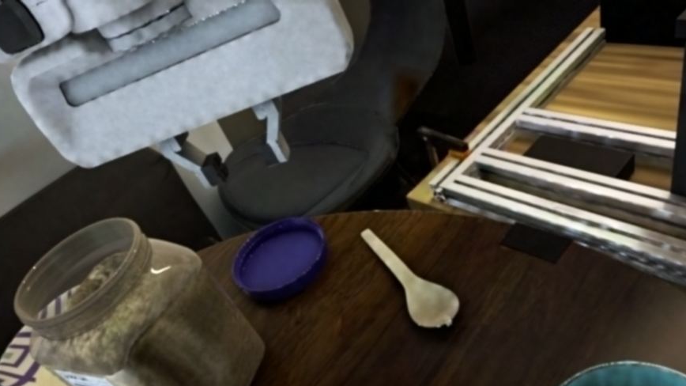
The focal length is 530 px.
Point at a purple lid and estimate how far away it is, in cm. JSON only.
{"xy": [292, 240], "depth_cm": 52.6}
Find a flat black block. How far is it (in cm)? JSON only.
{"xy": [588, 157], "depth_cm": 78.2}
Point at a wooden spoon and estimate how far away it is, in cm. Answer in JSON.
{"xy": [439, 300], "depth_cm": 41.3}
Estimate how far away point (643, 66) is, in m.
0.948
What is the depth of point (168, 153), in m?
0.348
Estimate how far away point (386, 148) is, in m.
1.760
